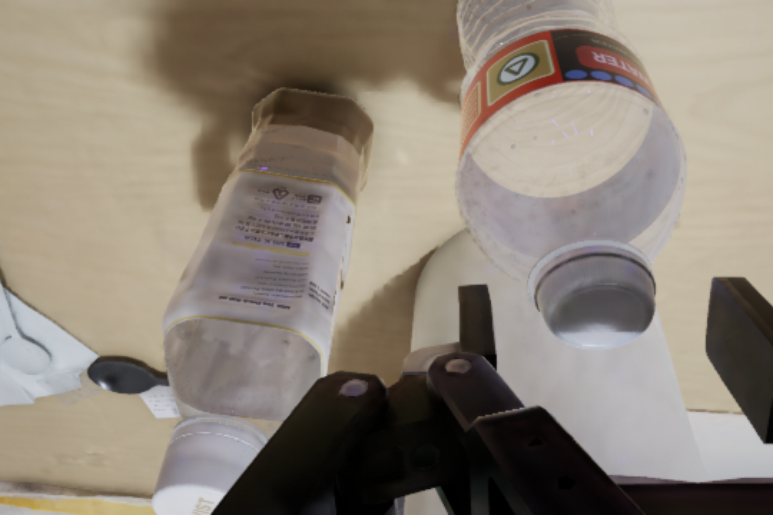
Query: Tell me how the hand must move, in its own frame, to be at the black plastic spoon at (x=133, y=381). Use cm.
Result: left 28 centimeters, then down 20 centimeters, then forward 27 centimeters
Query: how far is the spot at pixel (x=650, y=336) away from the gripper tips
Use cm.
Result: 16 centimeters
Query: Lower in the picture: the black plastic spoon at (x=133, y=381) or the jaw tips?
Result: the black plastic spoon at (x=133, y=381)
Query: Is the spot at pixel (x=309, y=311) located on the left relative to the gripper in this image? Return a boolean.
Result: true
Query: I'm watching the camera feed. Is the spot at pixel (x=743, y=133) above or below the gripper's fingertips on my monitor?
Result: above
